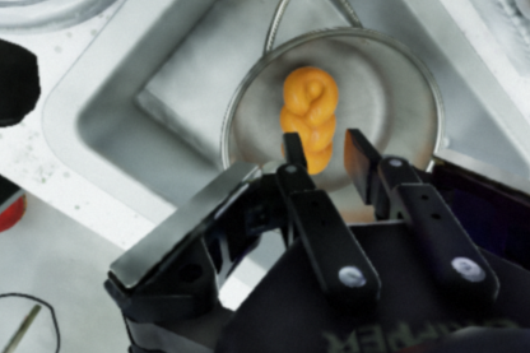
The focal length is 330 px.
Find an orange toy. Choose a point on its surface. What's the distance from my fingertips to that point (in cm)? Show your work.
Where the fingertips would meet: at (321, 146), depth ≈ 17.1 cm
Orange toy: at (301, 87), depth ≈ 21.5 cm
Forward = object depth − fingertip depth = 21.5 − 17.1 = 4.4 cm
Right of the fingertips ≈ -0.6 cm
Down from the fingertips ≈ -3.7 cm
Total distance = √(forward² + right² + down²) = √(4.4² + (-0.6)² + (-3.7)²) = 5.8 cm
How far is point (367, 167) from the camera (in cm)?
13.6
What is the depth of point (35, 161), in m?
0.16
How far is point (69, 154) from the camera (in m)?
0.16
